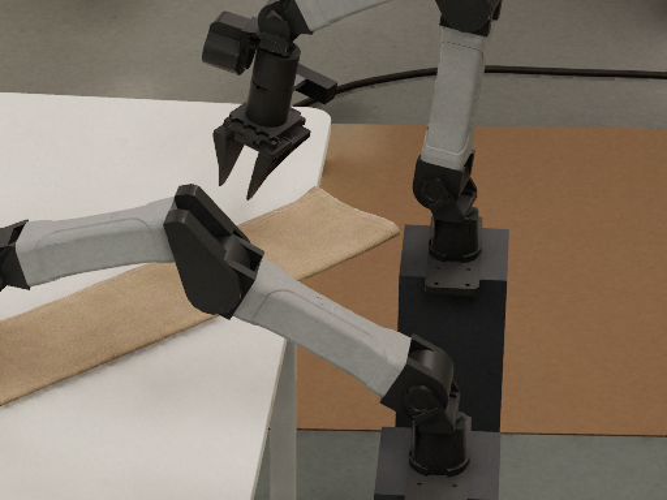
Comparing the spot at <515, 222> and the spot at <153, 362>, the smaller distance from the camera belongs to the spot at <153, 362>.
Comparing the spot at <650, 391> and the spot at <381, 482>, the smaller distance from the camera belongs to the spot at <381, 482>.
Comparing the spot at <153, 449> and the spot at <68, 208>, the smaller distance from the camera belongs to the spot at <153, 449>.
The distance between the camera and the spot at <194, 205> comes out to 2.87 m.
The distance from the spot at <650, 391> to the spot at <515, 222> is 0.66 m.
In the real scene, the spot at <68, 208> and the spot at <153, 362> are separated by 0.42 m, point to point.
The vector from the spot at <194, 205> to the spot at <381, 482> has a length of 0.38 m.
